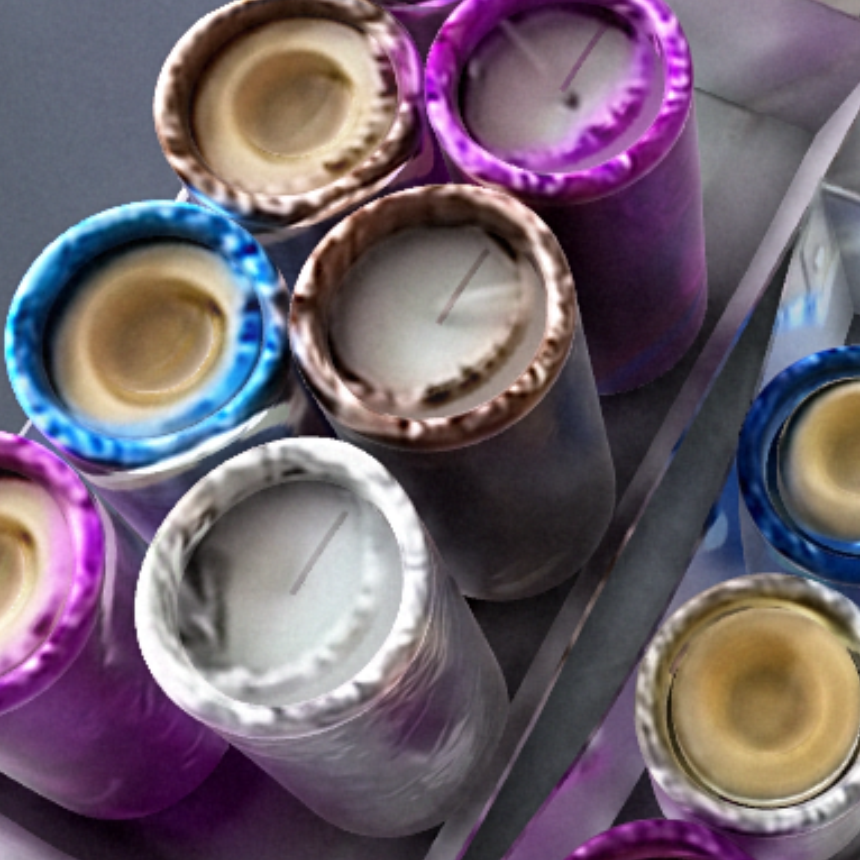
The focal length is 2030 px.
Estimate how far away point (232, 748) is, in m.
0.447
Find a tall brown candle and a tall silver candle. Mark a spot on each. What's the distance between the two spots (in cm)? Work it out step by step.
Tall brown candle: pixel (427, 337), depth ≈ 37.4 cm
Tall silver candle: pixel (245, 571), depth ≈ 35.8 cm
Gap in the image plane ≈ 5.1 cm
Depth gap = 37.4 - 35.8 = 1.6 cm
Straight-line distance = √(gap in the image plane² + depth gap²) = √(5.1² + 1.6²) = 5.3 cm
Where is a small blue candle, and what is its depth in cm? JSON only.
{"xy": [847, 438], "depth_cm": 41.4}
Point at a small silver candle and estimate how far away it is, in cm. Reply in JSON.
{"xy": [771, 685], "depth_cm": 39.8}
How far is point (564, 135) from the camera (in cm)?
39.0
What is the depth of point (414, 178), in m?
0.396
